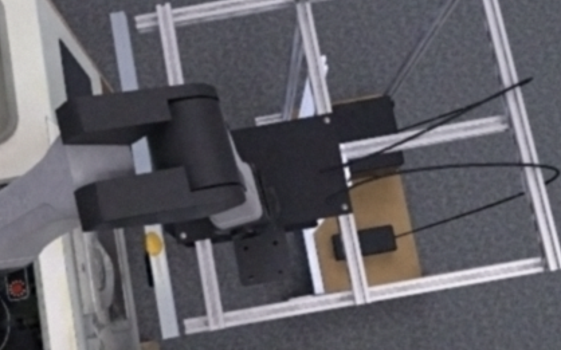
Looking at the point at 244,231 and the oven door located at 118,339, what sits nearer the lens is the point at 244,231.
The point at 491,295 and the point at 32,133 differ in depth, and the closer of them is the point at 32,133.
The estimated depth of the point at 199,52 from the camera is 5.4 feet.
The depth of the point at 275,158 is 2.8 feet.
